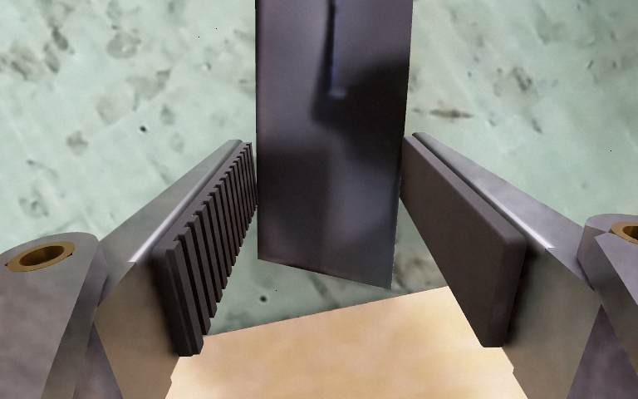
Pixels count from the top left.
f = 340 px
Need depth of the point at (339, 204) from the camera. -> ~10.8 centimeters
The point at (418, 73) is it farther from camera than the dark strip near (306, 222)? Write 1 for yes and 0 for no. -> 1
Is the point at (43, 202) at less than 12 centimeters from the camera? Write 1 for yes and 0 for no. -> 0
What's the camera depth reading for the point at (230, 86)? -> ~17.4 centimeters
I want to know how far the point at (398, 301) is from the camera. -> ~16.6 centimeters
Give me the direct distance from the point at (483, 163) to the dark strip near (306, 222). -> ~10.3 centimeters
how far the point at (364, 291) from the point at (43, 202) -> ~17.4 centimeters
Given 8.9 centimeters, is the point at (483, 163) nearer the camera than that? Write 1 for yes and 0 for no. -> 0
